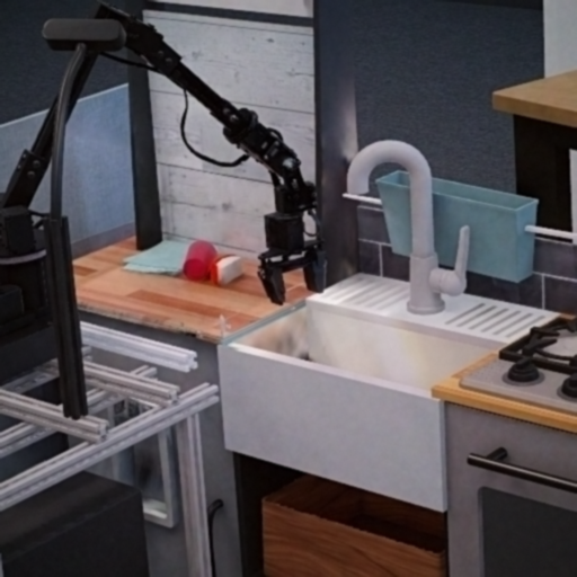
I'm trying to figure out if the knob at (527, 373) or the mint green folded cloth at (158, 255) is closer to the camera. Which?
Answer:
The knob at (527, 373) and the mint green folded cloth at (158, 255) differ in depth, and the closer of them is the knob.
Estimate the camera's range to the tap spout at (396, 150). I need it in centimetres.
Answer:
Along the camera's viewing axis, the tap spout at (396, 150) is 237 centimetres out.
I need to know which is nearer the camera, the pinkish red cup at (197, 257) or point (177, 74).
Answer:
Out of the pinkish red cup at (197, 257) and point (177, 74), closest to the camera is point (177, 74).
How far away from the viewer does the tap lever at (456, 282) sit, in centimetres?
Answer:
Along the camera's viewing axis, the tap lever at (456, 282) is 239 centimetres out.
So how far away from us is point (107, 292) in this picture, in centimetres?
Answer:
Along the camera's viewing axis, point (107, 292) is 258 centimetres out.
